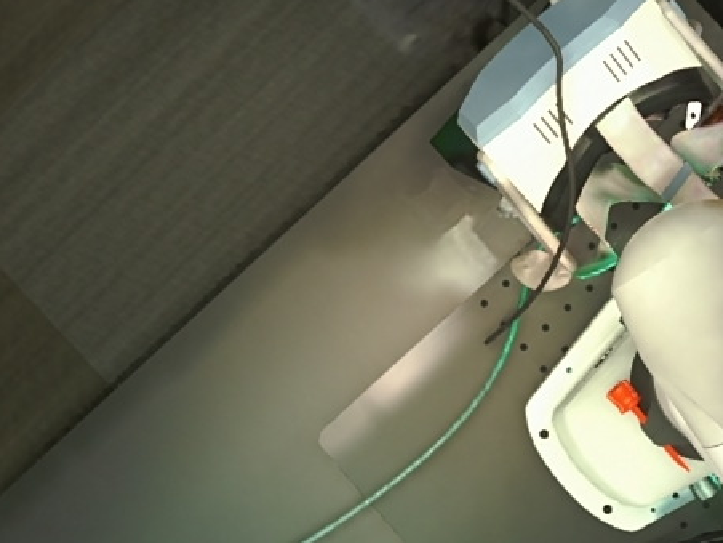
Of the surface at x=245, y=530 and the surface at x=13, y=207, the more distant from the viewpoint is the surface at x=13, y=207.
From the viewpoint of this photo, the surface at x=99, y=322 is 2.17 m away.
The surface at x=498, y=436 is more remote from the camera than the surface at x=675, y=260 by 0.43 m.
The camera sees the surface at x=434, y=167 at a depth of 1.26 m.
